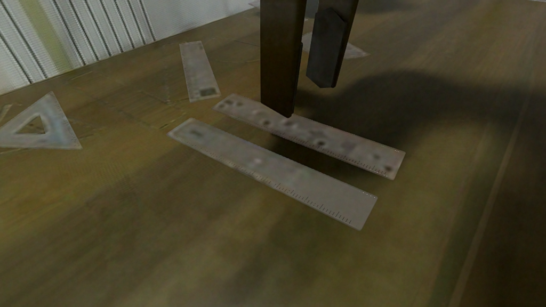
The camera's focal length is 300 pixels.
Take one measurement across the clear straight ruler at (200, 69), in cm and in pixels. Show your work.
Physical span ≈ 2.9 cm
Edges: (184, 73), (211, 68)
Apparent span = √((211 - 184)² + (73 - 68)²) = 27 px
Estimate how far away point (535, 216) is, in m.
0.163
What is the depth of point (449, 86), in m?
0.279
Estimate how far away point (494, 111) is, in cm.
24.3
